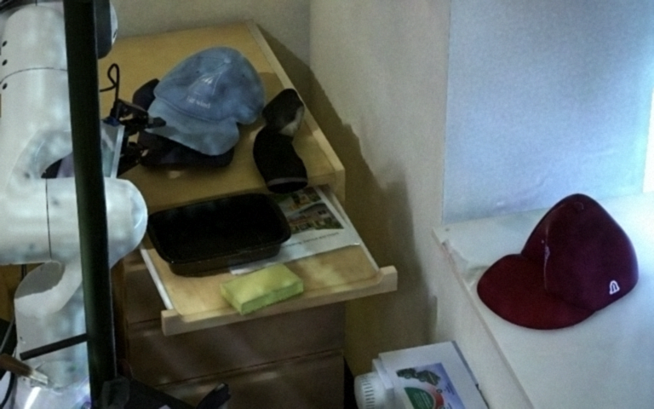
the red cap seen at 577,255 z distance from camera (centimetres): 341
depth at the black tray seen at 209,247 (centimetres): 368
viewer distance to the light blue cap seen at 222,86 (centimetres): 385
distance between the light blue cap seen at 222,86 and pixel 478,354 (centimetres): 69
